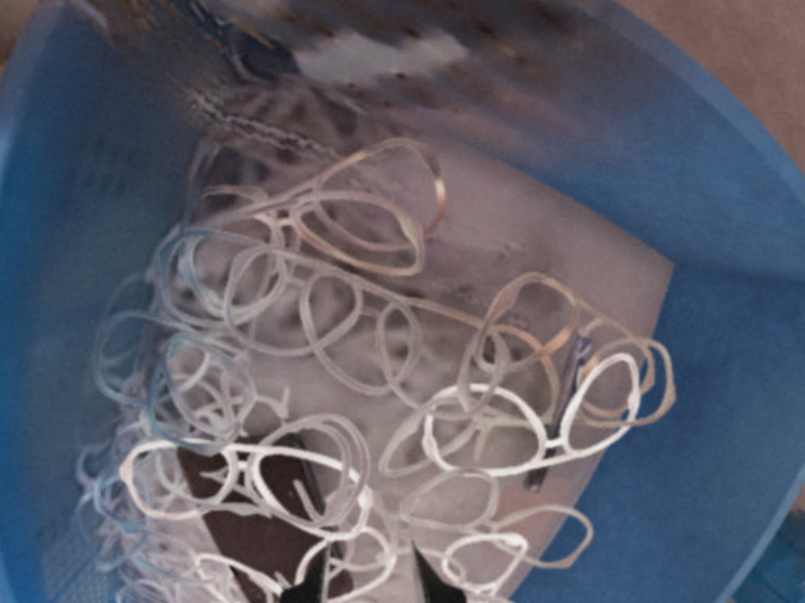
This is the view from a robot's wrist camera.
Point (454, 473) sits 7 centimeters from the gripper's fingertips.
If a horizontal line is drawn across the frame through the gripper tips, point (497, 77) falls above it.
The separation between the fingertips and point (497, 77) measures 20 centimeters.
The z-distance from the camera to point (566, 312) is 23 centimeters.
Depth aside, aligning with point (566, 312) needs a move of 12 centimeters right and 7 centimeters up.
